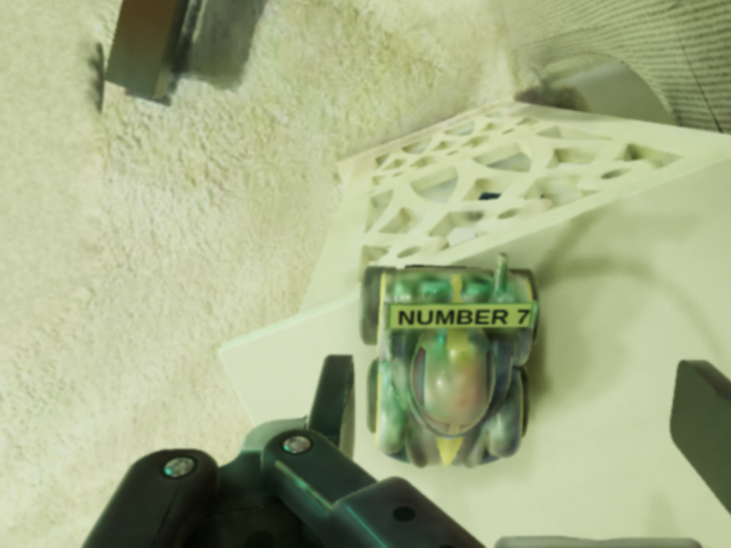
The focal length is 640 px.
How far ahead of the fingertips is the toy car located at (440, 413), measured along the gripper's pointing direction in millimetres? 38 millimetres.
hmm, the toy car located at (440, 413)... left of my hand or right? Left.
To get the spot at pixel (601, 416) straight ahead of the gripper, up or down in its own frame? Down.
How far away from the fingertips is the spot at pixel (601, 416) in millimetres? 120 millimetres.
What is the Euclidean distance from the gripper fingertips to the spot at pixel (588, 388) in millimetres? 111 millimetres.
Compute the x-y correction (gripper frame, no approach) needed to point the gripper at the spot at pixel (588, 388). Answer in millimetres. Right by 50 millimetres, then down by 50 millimetres.
